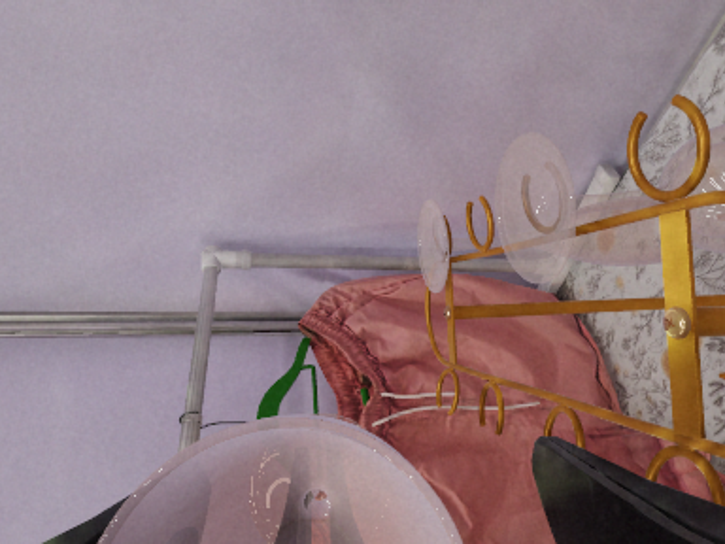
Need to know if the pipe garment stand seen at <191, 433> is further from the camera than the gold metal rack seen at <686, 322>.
Yep.

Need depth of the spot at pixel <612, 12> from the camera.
That's 57.9 cm.

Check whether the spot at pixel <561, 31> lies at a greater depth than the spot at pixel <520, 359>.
Nope.

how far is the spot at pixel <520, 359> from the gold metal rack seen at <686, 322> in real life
About 54.5 cm, straight-line.

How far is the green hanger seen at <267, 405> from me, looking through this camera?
That's 63.7 cm.

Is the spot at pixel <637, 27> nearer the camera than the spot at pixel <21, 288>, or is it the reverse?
The spot at pixel <637, 27> sits closer.

